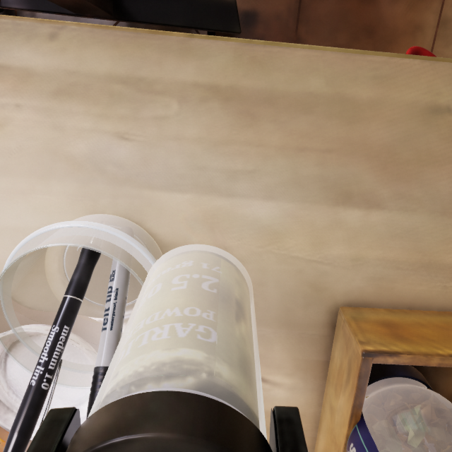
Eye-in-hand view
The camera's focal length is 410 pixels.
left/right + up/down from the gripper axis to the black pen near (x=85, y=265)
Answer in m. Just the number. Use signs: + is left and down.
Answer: [+0.070, +0.012]
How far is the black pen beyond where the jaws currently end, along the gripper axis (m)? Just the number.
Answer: 0.134
